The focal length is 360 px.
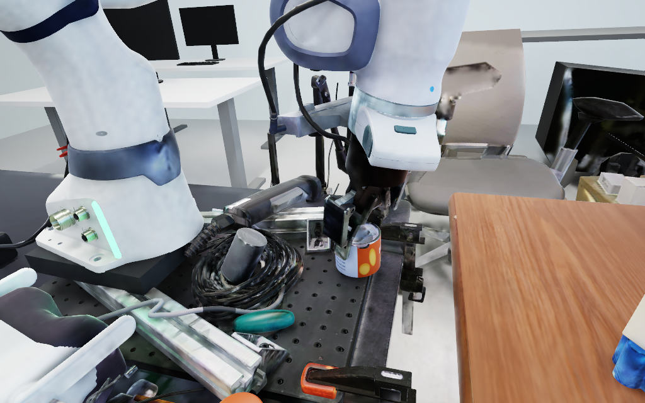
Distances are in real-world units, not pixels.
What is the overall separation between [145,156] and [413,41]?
0.313 meters

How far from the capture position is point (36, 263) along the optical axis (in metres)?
0.471

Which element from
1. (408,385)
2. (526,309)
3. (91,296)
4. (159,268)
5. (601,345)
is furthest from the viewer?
(91,296)

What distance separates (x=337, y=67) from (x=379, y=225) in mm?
239

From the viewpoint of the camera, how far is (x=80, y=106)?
0.372 metres

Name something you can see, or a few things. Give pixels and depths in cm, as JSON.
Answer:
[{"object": "dark grey handle", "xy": [269, 201], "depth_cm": 55.4}]

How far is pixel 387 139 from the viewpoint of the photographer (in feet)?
1.063

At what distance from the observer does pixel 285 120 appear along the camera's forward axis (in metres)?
0.395

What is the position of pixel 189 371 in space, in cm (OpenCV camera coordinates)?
(-13.5, 17.3, 36.5)

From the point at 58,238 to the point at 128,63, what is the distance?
270 mm

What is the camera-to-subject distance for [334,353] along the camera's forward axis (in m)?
0.385

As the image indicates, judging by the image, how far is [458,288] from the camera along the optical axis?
42.2cm

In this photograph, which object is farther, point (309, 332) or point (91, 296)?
point (91, 296)

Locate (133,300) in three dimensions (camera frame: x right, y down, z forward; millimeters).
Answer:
(-220, 115, 419)

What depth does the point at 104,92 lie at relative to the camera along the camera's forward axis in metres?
0.371

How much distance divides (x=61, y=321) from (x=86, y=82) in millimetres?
235

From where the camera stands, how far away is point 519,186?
1.210 meters

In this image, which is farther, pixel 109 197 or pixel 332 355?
pixel 109 197
